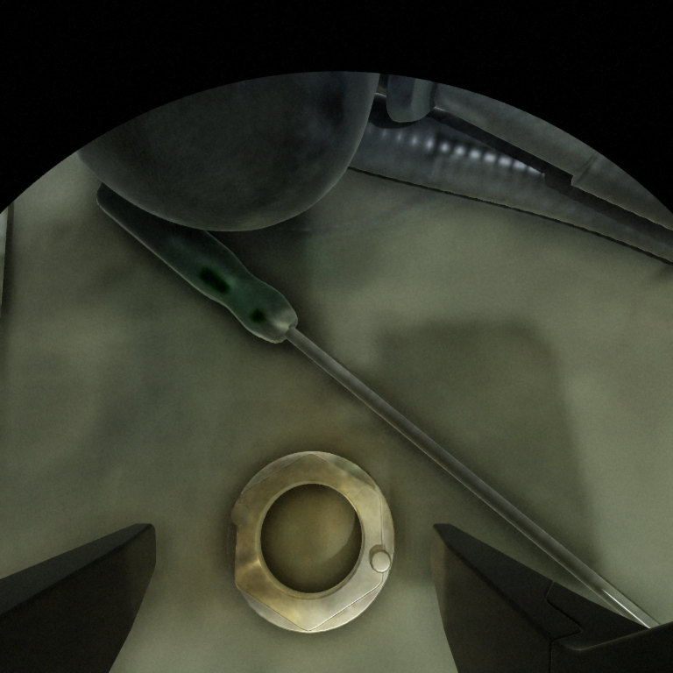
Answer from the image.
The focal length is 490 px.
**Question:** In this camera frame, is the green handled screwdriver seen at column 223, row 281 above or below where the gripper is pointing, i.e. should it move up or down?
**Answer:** Up

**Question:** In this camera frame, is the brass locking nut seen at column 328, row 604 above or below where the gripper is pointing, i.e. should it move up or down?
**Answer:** Down

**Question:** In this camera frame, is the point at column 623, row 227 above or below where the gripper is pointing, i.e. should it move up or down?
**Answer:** Up

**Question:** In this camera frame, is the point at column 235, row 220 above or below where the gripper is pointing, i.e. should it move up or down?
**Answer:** Up

